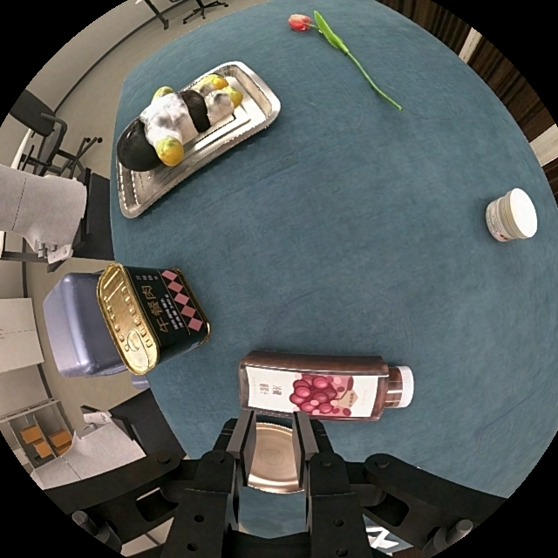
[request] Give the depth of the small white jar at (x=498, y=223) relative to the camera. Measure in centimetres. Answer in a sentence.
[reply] The small white jar at (x=498, y=223) sits about 14.5 centimetres away.
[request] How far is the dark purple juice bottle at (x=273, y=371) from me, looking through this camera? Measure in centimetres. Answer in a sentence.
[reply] The dark purple juice bottle at (x=273, y=371) sits about 17.4 centimetres away.
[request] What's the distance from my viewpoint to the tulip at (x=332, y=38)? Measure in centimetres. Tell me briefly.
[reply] Estimated at 18.7 centimetres.
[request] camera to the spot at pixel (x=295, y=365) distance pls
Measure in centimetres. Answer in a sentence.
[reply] That's 17.5 centimetres.
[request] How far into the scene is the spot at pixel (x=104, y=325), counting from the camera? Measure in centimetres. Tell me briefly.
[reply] Looks like 33.5 centimetres.
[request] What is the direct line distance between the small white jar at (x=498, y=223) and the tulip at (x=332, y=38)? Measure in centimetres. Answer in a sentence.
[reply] My estimate is 35.7 centimetres.
